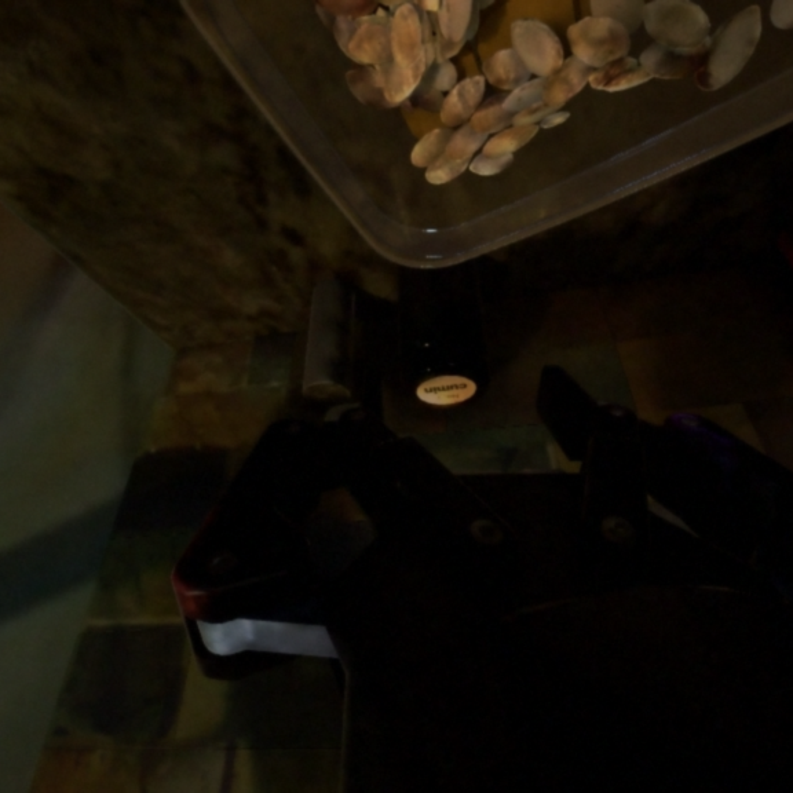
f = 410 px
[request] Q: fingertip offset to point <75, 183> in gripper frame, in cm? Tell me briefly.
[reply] 18.4 centimetres to the left, 7.7 centimetres up and 7.6 centimetres forward, relative to the hand.
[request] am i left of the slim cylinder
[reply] No.
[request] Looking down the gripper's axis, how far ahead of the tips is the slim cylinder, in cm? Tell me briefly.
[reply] Around 6.2 centimetres to go.
